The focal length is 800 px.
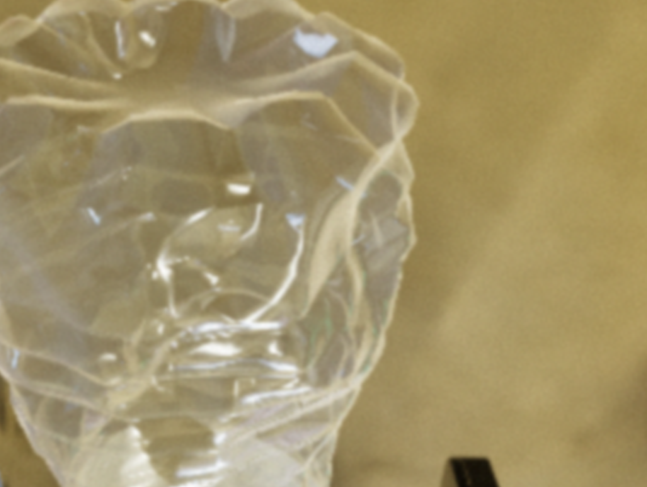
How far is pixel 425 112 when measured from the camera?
0.465 feet

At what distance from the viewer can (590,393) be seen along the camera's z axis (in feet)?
0.586

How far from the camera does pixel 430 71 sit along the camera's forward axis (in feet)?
0.453

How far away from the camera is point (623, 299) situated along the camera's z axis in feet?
0.544

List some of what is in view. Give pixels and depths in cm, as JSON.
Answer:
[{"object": "clear bottle", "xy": [129, 182], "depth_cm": 7.7}]

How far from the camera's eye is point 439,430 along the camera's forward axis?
18.1 centimetres

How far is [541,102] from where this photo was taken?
0.143 m

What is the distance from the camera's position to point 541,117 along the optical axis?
0.473ft

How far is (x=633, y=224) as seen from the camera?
15.7 centimetres
